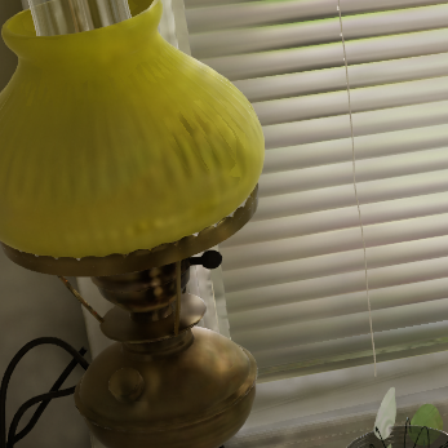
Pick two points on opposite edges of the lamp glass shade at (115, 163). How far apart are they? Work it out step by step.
True span ≈ 14.1 cm
Endpoints: (105, 27), (122, 254)
Span in pixels = √((122 - 105)² + (254 - 27)²) = 228 px
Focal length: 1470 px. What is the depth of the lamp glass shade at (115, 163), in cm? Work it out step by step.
Distance from the camera = focal length · true span / span in pixels = 1470 · 14.1 / 228 = 90.9 cm
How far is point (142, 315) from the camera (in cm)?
105.1
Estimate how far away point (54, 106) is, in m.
0.93
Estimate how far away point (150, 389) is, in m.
1.04
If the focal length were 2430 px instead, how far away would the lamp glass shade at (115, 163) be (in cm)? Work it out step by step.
Distance from the camera = focal length · true span / span in pixels = 2430 · 14.1 / 228 = 150.3 cm
